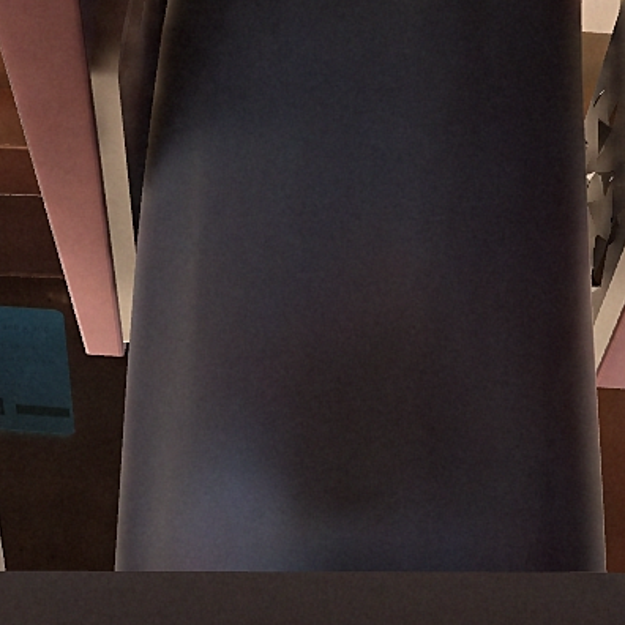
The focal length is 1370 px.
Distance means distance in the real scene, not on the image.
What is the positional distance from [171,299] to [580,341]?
3.0 centimetres

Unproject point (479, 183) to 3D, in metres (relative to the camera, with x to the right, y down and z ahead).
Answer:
(0.012, -0.010, 0.101)

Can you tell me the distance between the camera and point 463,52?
0.105 meters

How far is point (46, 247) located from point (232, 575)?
47.8 centimetres

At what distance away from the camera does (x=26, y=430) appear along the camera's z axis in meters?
0.566

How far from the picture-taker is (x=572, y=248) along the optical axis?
0.103 metres

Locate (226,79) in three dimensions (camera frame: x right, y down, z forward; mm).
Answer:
(-7, -18, 106)

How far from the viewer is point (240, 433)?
9.6cm

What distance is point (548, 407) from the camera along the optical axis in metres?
0.097

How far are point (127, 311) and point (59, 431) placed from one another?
44.8 centimetres

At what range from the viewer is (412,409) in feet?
0.313

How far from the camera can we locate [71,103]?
10.1cm

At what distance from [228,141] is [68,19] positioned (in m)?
0.016

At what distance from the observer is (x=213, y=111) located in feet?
0.347

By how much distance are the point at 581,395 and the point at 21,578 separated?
0.228 ft

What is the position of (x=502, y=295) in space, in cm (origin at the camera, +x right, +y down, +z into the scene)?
(1.4, -0.1, 9.8)

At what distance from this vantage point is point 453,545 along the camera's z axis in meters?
0.092
